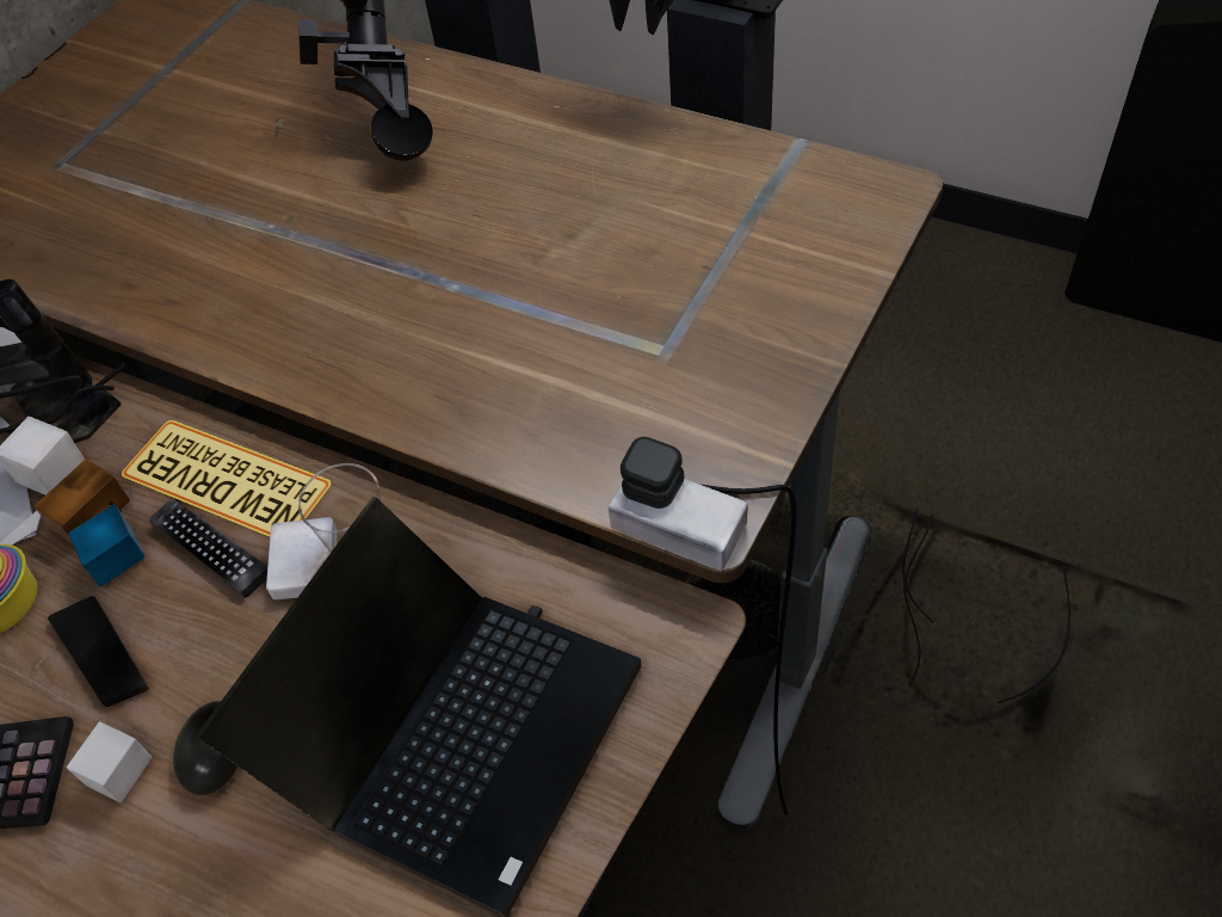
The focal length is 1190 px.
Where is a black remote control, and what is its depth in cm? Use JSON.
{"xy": [241, 577], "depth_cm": 141.1}
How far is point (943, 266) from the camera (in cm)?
280.4
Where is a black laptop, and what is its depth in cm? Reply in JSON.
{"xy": [403, 653], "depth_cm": 128.9}
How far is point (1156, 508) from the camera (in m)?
2.360
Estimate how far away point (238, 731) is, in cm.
114.5
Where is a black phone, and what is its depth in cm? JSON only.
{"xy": [102, 668], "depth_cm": 135.6}
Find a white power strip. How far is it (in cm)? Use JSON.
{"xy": [707, 511], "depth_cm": 131.7}
